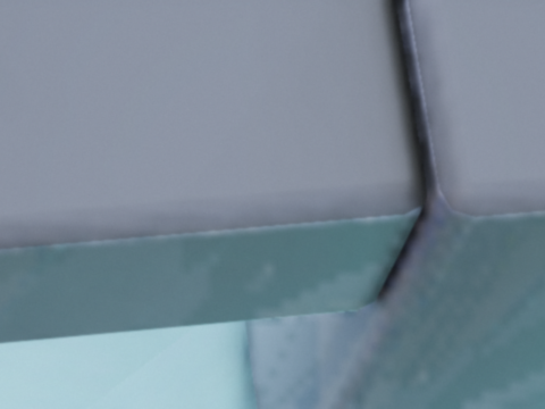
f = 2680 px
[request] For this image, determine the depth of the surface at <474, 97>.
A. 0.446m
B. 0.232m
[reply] A.
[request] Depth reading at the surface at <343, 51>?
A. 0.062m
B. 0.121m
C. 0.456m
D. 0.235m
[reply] C.
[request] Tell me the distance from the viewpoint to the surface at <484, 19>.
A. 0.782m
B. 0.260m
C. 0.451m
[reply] C.
